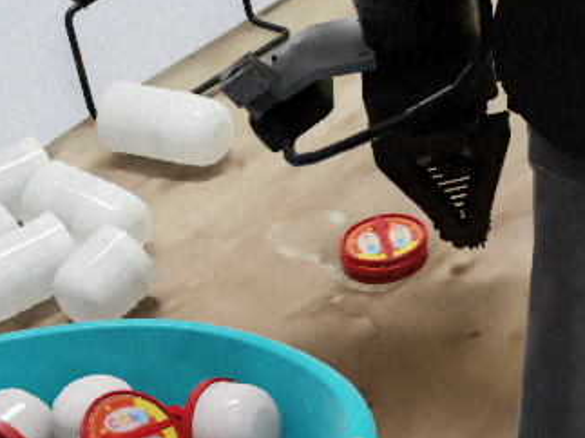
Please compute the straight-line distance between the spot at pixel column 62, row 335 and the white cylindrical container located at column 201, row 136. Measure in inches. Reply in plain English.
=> About 10.8 inches, straight-line.
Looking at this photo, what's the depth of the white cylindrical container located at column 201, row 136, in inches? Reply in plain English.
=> Estimated at 52.3 inches.
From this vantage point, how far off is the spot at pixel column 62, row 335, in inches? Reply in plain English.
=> I'd say 42.7 inches.
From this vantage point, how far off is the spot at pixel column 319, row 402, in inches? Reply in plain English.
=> Roughly 39.7 inches.
